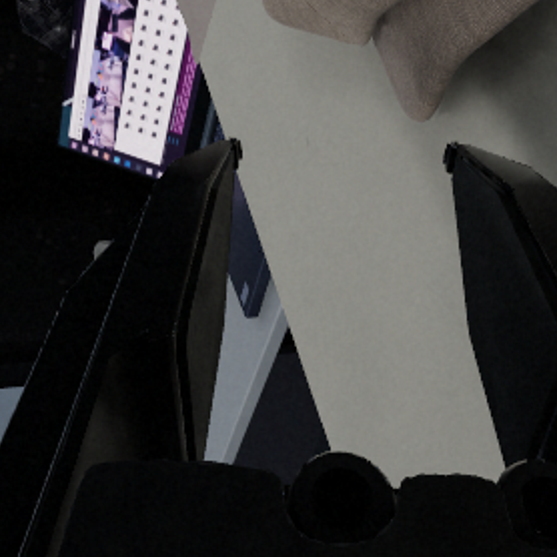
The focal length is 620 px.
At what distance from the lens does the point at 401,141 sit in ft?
0.65

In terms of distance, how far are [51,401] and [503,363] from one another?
0.170ft

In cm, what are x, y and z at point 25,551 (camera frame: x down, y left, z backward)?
(1.7, 1.7, -4.7)

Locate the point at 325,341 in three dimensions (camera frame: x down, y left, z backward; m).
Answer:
(0.021, -0.018, -0.251)

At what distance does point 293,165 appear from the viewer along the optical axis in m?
0.27

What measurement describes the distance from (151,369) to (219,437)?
0.83 metres

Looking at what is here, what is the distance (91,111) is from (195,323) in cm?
87.1

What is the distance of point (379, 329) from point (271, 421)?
1.64 meters

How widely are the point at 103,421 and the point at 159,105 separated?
830 millimetres

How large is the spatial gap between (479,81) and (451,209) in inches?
1.46

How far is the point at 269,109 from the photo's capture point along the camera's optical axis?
29.6cm

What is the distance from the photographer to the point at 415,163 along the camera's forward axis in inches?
7.55

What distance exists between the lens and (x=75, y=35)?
0.80 meters

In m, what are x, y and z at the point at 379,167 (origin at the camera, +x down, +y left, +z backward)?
(-0.039, -0.035, -0.210)

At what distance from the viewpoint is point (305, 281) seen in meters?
0.27

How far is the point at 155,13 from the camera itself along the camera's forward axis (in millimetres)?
760

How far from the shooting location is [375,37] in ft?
0.63

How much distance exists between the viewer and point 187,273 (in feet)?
0.21
